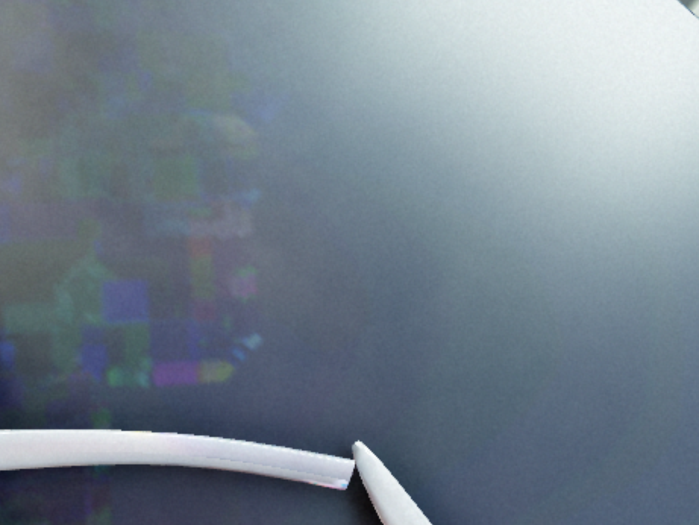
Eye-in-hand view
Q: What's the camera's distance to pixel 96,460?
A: 0.21 meters
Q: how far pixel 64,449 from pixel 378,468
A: 0.06 meters
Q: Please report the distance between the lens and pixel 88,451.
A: 0.21 meters
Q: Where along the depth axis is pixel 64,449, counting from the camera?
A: 0.21 meters
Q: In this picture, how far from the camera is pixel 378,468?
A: 0.22 meters
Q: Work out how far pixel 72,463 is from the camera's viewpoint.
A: 0.21 meters
